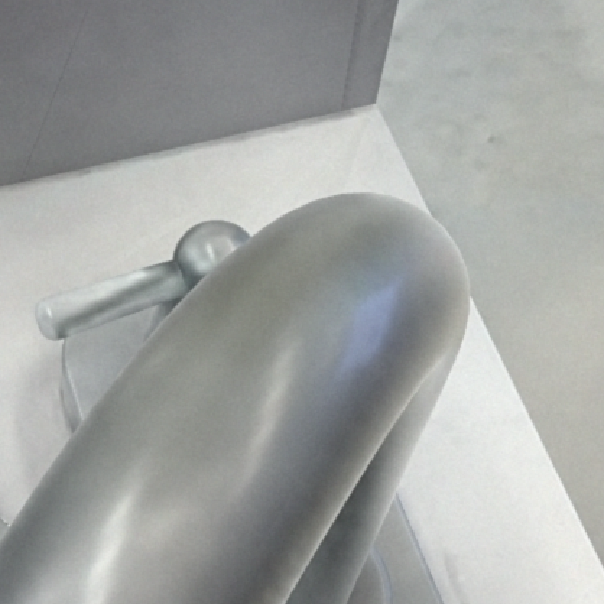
Query: Is the spot at 54,205 in excess of 10 centimetres from the lens? Write 1 for yes and 0 for no.
Result: 1
Query: For this image, determine the depth of the spot at 192,103. [centimeters]
Result: 28.9 centimetres
Query: Which is at a greater distance from the camera, the spot at 113,158 or the spot at 369,418?
Result: the spot at 113,158
